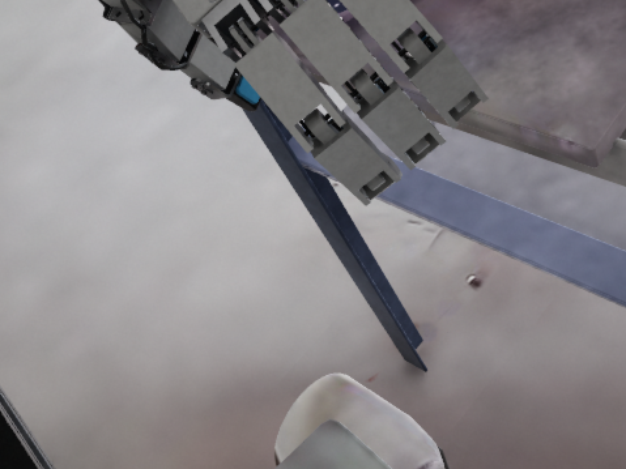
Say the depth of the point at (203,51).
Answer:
56.7 cm.
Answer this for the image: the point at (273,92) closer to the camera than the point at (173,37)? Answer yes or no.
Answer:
Yes.
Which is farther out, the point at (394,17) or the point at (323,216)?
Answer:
The point at (323,216).
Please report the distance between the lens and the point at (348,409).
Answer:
115.6 cm.
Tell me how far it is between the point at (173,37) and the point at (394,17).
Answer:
16.5 cm.
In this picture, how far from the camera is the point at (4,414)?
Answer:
123.9 cm.
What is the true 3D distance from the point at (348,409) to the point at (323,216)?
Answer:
25.7 cm.
